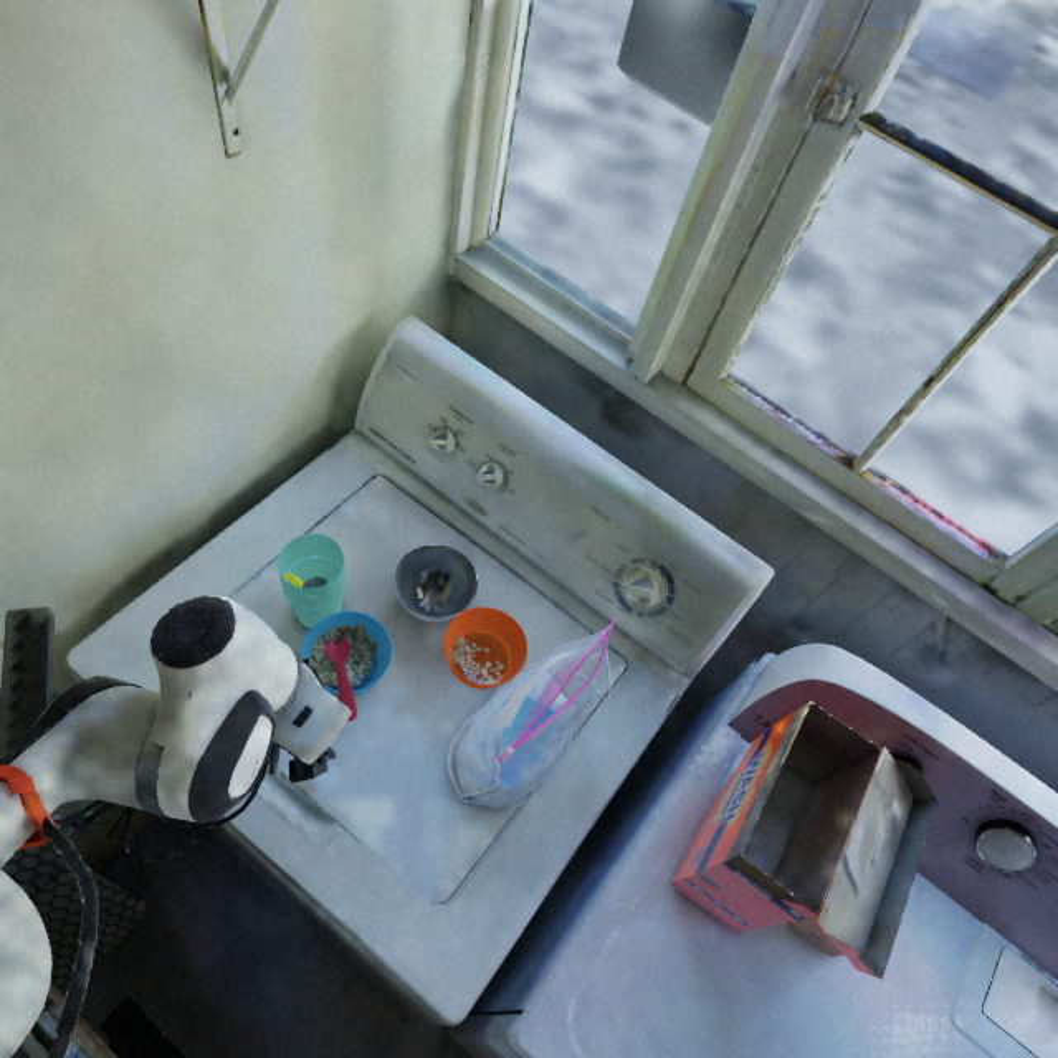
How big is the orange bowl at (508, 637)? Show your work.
Physical span ≈ 11.6 cm
Opposite edges: (449, 664), (522, 628)
Span in pixels = √((522 − 449)² + (664 − 628)²) = 81 px
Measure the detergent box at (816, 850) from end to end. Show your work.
Physical span ≈ 24.0 cm
Opposite edges: (780, 924), (871, 742)
Span in pixels = √((871 − 780)² + (924 − 742)²) = 203 px
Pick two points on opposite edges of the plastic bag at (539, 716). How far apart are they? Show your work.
Physical span ≈ 27.4 cm
Opposite edges: (457, 794), (607, 653)
Span in pixels = √((607 − 457)² + (794 − 653)²) = 206 px
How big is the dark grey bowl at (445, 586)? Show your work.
Physical span ≈ 12.3 cm
Opposite edges: (393, 582), (477, 582)
Span in pixels = 477 − 393 = 84 px
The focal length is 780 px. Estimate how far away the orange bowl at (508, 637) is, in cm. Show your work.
Distance from the camera = focal length × physical span ÷ span in pixels = 780 × 11.6 ÷ 81 = 111.7 cm
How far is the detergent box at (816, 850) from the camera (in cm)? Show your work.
Distance from the camera = focal length × physical span ÷ span in pixels = 780 × 24.0 ÷ 203 = 92.2 cm
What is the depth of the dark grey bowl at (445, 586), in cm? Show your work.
Distance from the camera = focal length × physical span ÷ span in pixels = 780 × 12.3 ÷ 84 = 114.2 cm
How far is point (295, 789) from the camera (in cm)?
102.2
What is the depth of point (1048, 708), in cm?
118.8
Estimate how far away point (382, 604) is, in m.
1.158
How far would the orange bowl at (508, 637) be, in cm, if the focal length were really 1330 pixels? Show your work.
Distance from the camera = focal length × physical span ÷ span in pixels = 1330 × 11.6 ÷ 81 = 190.5 cm
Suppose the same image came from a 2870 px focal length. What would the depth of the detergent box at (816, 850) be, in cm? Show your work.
Distance from the camera = focal length × physical span ÷ span in pixels = 2870 × 24.0 ÷ 203 = 339.3 cm
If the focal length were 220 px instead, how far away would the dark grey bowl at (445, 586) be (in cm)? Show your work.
Distance from the camera = focal length × physical span ÷ span in pixels = 220 × 12.3 ÷ 84 = 32.2 cm
